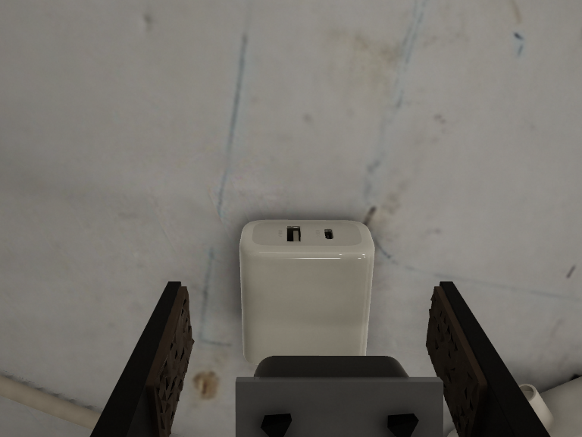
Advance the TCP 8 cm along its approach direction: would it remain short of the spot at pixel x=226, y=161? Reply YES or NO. NO
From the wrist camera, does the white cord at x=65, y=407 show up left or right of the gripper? left
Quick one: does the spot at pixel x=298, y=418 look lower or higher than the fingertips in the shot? lower
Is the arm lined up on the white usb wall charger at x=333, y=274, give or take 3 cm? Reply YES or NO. YES
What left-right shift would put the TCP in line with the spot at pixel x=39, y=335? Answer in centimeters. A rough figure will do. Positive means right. -11
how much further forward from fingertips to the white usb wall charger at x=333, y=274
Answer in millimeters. 10
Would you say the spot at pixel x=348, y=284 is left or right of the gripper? right
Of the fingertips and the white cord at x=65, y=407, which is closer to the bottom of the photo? the white cord at x=65, y=407
